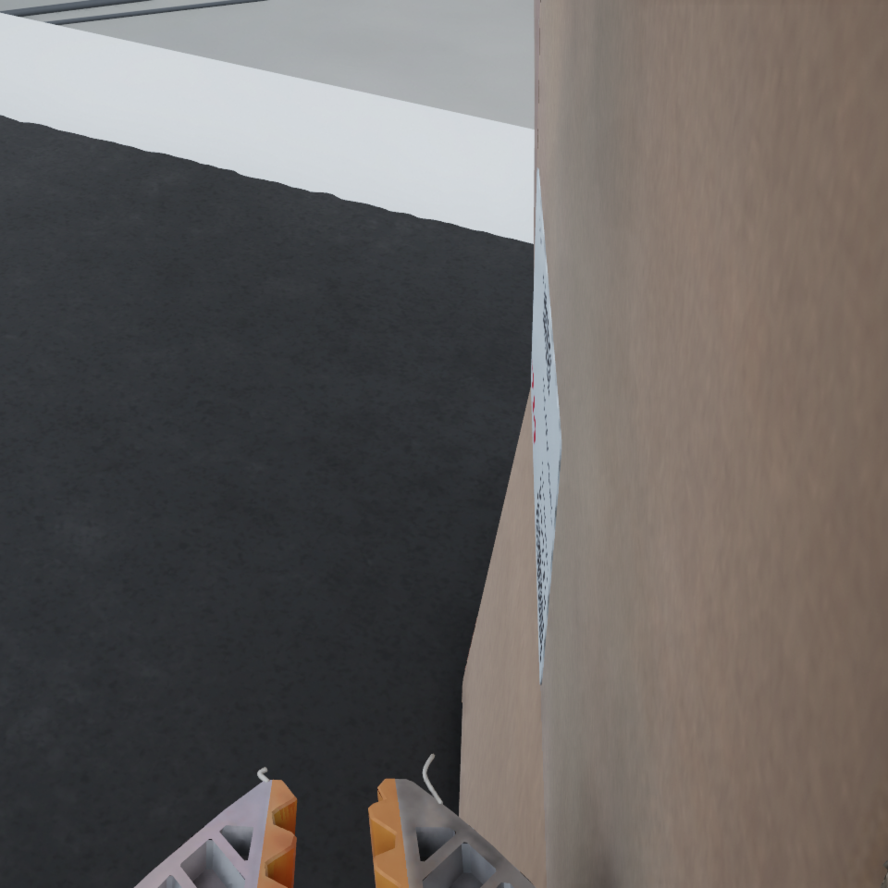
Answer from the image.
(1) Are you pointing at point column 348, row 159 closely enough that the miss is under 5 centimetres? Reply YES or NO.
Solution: YES
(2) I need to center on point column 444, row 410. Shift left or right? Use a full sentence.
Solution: Point column 444, row 410 lies to the gripper's right.
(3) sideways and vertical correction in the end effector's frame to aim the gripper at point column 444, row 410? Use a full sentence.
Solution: To line the gripper up with point column 444, row 410 in its own frame, it should move 2.7 centimetres to the right and 6.5 centimetres down.
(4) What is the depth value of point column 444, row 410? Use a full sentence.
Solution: The range from the camera to point column 444, row 410 is 36.8 centimetres.
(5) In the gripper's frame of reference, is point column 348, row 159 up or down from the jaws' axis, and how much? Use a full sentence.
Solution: In the gripper's own frame, the vertical correction needed to align with point column 348, row 159 is 2.4 centimetres down.
